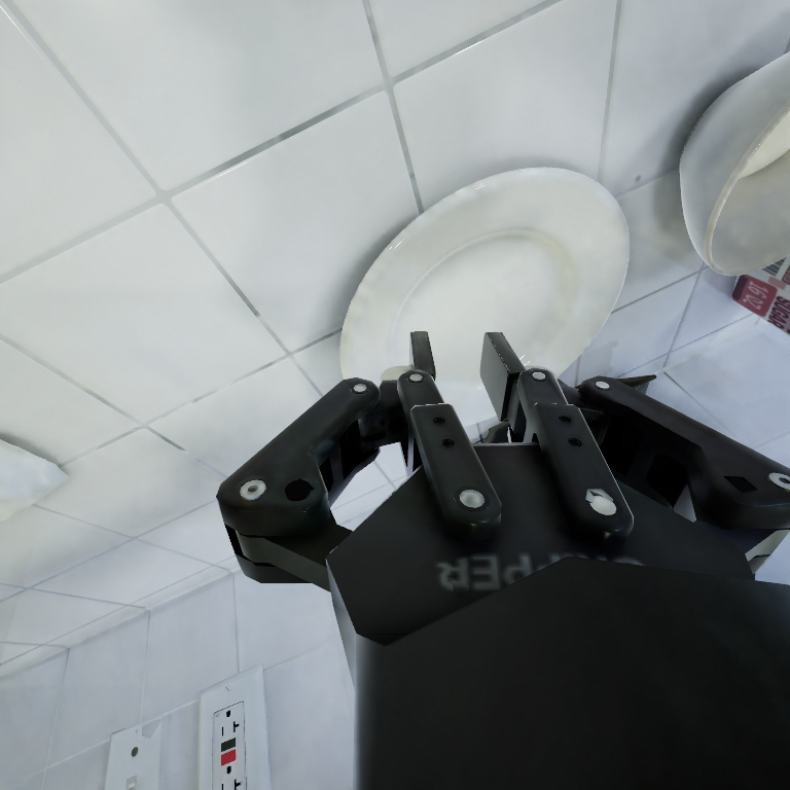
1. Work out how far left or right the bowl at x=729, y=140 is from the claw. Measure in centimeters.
right 14.3 cm
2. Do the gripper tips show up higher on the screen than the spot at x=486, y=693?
yes
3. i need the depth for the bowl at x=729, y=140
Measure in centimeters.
19.4 cm
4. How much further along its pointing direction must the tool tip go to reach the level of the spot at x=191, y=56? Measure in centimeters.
3.8 cm
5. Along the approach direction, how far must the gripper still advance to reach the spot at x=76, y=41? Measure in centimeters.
2.7 cm
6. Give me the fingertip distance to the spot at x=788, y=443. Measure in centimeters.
40.4 cm
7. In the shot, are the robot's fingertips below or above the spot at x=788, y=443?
above
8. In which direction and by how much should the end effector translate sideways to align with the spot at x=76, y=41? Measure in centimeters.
left 13.5 cm
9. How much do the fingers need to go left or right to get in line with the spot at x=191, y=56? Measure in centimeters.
left 10.1 cm
